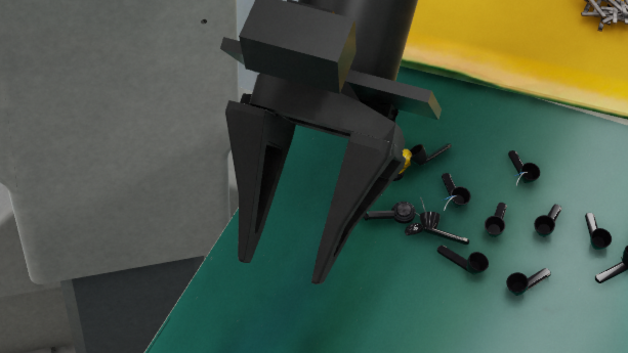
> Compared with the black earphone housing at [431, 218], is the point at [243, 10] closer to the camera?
no
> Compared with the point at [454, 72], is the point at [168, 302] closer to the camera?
no
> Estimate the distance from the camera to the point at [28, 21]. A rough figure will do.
28 inches
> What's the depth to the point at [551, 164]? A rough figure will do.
30 inches
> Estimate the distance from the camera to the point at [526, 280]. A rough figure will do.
27 inches
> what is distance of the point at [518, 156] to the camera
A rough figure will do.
30 inches
